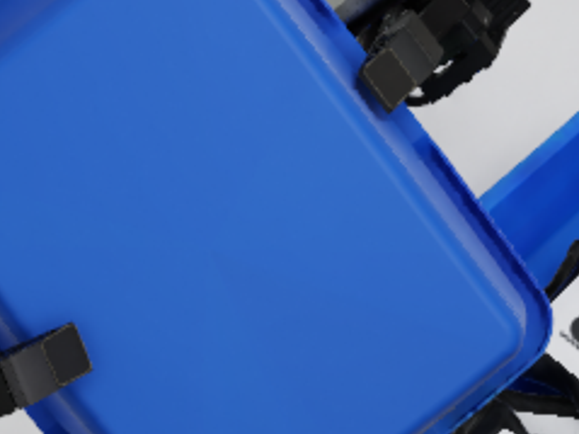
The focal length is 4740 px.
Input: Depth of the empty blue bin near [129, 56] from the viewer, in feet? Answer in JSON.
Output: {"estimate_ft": 7}
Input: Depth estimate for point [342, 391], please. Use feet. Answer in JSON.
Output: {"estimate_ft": 8}
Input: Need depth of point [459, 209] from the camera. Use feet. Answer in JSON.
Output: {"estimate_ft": 8}
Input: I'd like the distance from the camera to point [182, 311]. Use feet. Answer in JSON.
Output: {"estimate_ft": 8}
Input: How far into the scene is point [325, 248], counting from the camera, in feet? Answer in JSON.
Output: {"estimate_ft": 8}
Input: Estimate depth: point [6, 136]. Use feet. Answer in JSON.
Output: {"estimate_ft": 7}
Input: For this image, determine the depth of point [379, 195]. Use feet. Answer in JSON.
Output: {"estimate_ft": 8}
